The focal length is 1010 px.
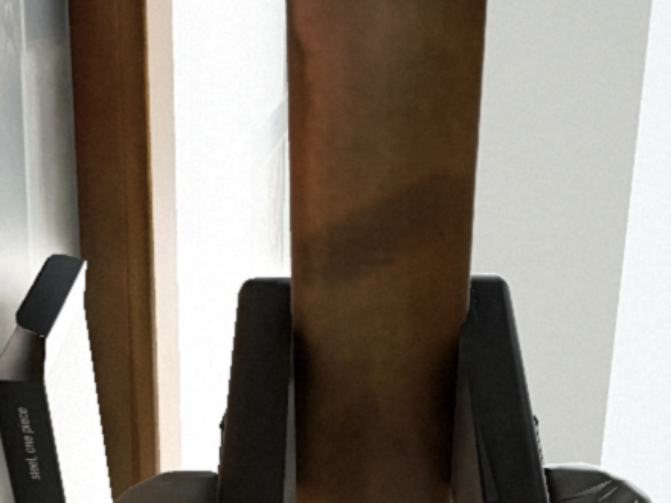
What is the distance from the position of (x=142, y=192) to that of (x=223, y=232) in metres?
0.40

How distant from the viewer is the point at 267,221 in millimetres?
1160

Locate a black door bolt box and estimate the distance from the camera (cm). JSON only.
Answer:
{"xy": [64, 424], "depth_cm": 36.5}

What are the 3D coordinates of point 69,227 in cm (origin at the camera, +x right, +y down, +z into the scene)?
(-11.2, -1.0, 42.4)

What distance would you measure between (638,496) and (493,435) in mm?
15

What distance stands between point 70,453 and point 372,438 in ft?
0.92

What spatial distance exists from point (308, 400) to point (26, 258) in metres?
0.28

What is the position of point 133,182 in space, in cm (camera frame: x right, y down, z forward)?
(-8.7, -3.0, 43.2)

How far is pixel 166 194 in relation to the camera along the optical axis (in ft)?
1.54

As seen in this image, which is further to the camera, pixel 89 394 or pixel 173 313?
pixel 173 313

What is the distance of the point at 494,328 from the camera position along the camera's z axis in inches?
4.45

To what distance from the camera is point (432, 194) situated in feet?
0.34

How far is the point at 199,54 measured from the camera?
69.4 centimetres

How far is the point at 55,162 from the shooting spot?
15.83 inches

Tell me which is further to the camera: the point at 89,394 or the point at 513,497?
the point at 89,394

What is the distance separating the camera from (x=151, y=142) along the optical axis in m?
0.43

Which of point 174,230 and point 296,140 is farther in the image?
point 174,230

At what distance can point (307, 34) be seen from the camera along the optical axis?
0.10 metres
